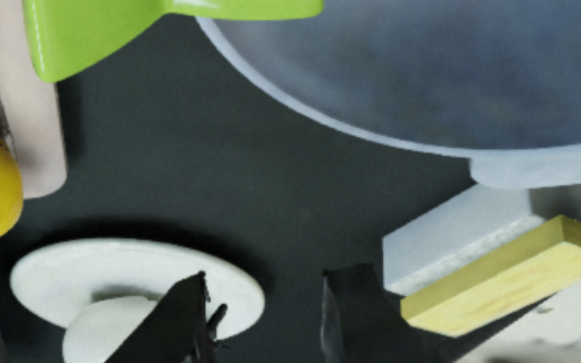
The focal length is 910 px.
(1) How far is point (41, 39) to the yellow block at (570, 245)?
Solution: 21 centimetres
(2) What's the depth of the yellow block at (570, 245) in this frame?
Solution: 27 centimetres
(3) Range to point (41, 39)?
Solution: 9 centimetres
(4) Looking at this photo, what's the depth of point (440, 53)?
Solution: 20 centimetres
(5) What depth does the camera see point (89, 144) at?
Solution: 29 centimetres
(6) is point (55, 112) further away than 20 centimetres from cam
Yes or no?
Solution: yes
(7) Tell me how far into the scene point (16, 158) sits, measured from the camera.
Solution: 27 centimetres
(8) Which is more close to camera, point (195, 256) or point (253, 111)?
Solution: point (253, 111)
